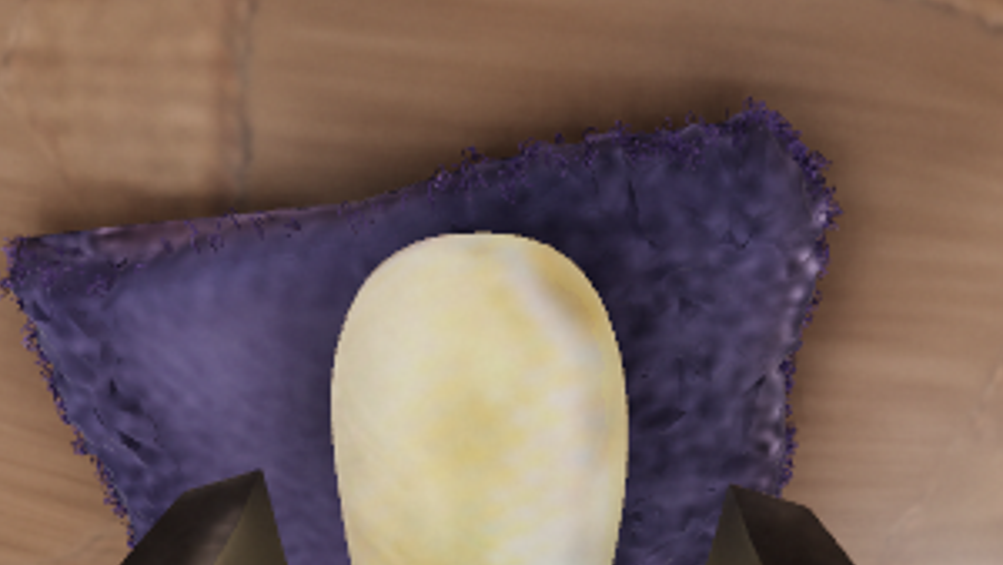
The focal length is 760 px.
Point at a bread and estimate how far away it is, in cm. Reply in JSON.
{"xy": [459, 473], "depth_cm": 7.2}
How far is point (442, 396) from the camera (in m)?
0.069
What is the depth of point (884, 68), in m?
0.083
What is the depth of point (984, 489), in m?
0.122
